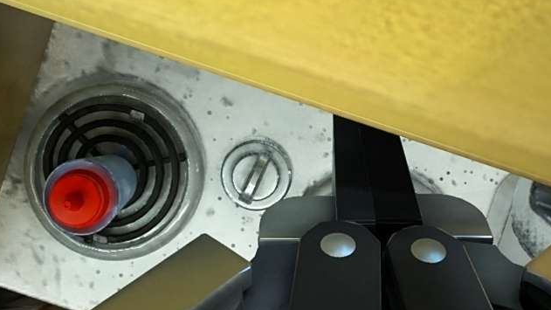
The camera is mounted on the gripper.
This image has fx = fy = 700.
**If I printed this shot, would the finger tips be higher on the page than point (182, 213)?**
Yes.

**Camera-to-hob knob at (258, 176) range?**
50.1 centimeters.

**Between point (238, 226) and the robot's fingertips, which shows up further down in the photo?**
Point (238, 226).

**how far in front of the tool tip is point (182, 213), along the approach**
28.3 centimeters.

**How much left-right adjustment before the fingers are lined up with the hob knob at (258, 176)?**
4.3 centimeters to the left.

